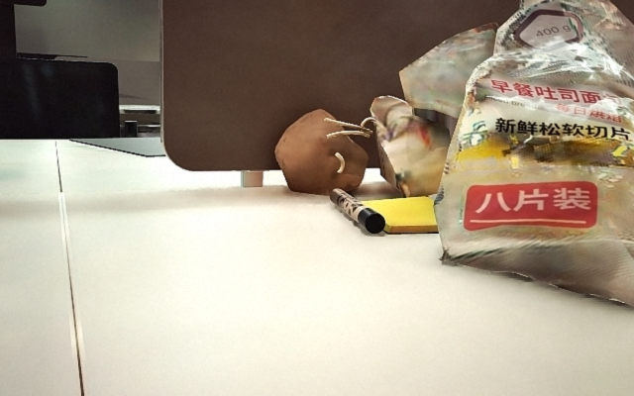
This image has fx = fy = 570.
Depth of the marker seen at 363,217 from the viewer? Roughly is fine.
44 centimeters

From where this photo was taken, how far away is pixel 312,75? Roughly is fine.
65 centimeters

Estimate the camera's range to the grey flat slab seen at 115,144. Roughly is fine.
111 centimeters

